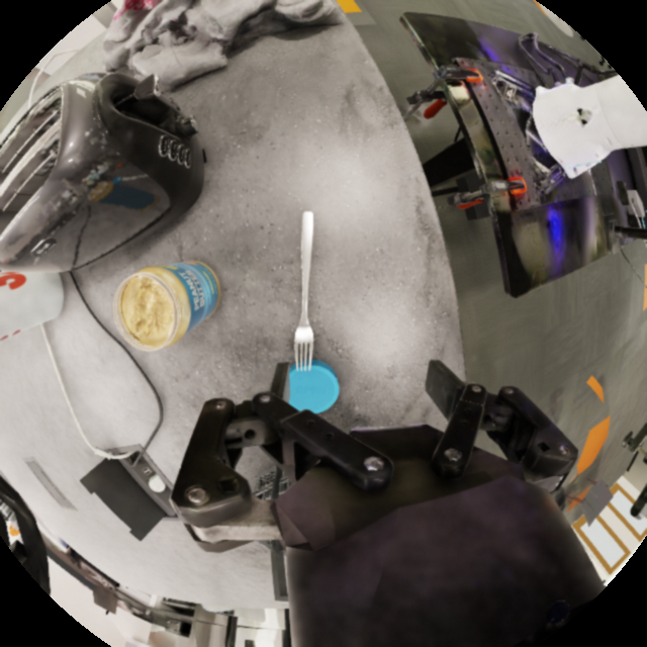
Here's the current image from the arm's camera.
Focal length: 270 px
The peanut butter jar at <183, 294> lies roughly one hundred fifty-three millimetres from the fingertips.
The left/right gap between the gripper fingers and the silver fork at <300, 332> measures forty-three millimetres left.
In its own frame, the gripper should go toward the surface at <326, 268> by twelve millimetres left and fifty millimetres up.
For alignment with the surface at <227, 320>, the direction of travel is left.
